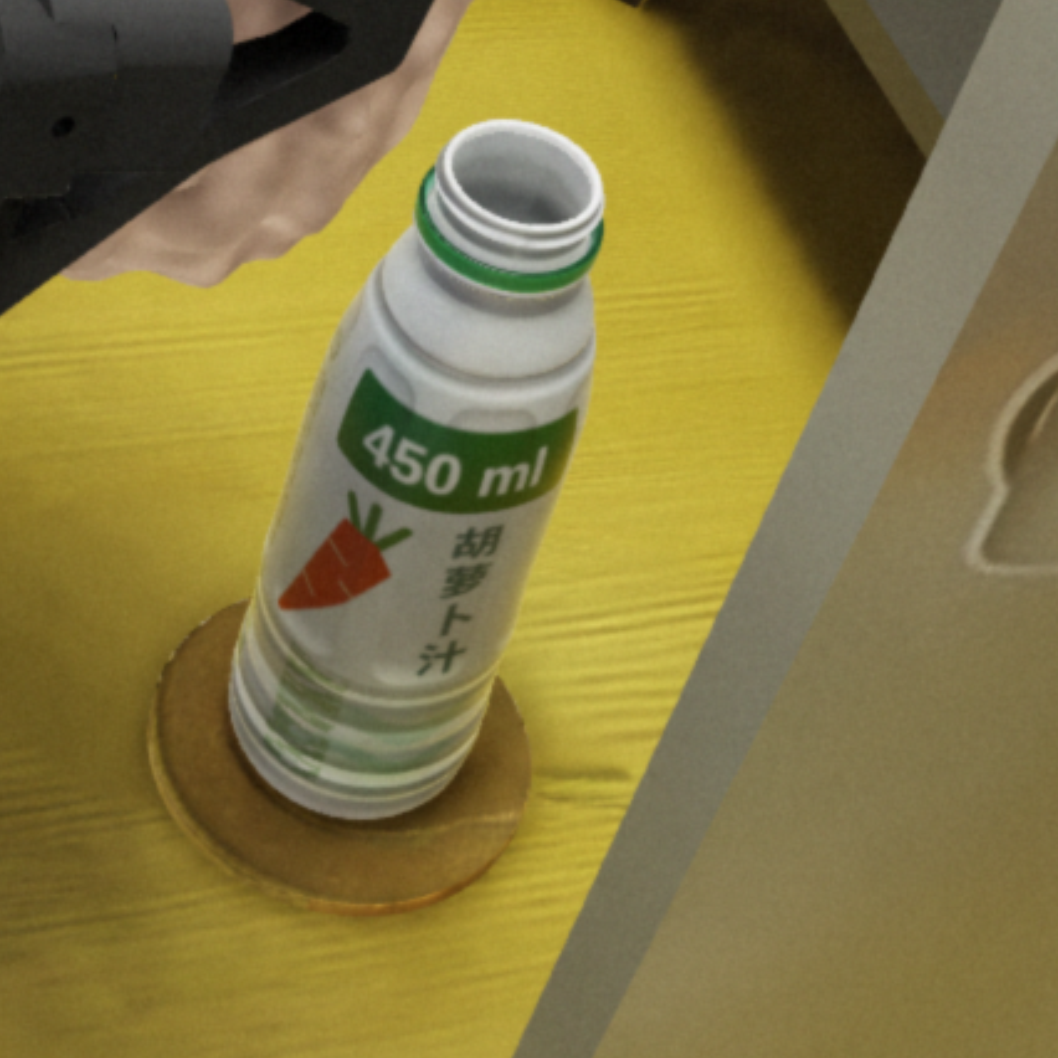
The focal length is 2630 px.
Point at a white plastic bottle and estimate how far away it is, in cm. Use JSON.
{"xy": [438, 425], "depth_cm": 56.3}
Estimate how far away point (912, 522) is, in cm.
29.6
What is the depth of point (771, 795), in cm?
33.3
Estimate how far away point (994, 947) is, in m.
0.382
